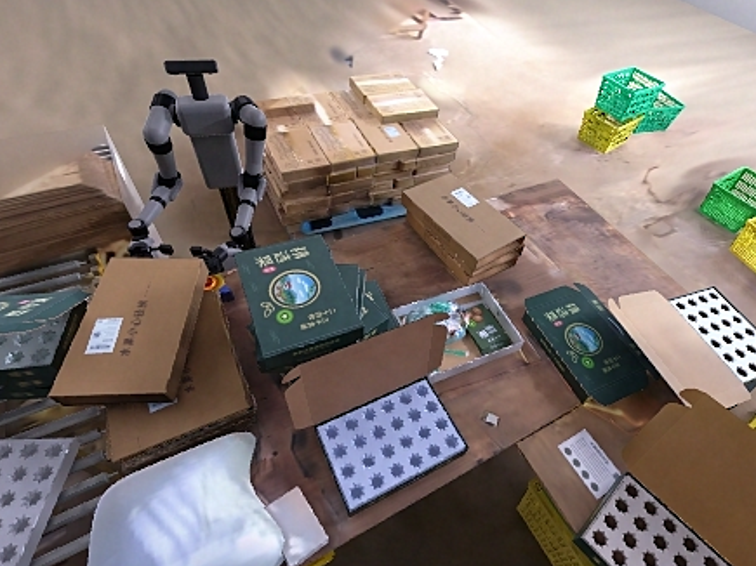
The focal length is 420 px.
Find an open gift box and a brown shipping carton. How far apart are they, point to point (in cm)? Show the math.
Open gift box: pixel (694, 460), depth ≈ 136.3 cm
Brown shipping carton: pixel (131, 320), depth ≈ 137.9 cm
Difference across the image ≈ 190.8 cm
Depth difference = 137.9 − 136.3 = 1.6 cm
Distance = √(difference across the image² + depth difference²) = √(190.8² + 1.6²) = 190.8 cm
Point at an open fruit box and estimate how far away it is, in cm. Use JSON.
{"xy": [669, 341], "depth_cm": 170.1}
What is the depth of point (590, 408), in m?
1.64
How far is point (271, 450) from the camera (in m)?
1.40
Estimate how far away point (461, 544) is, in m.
1.94
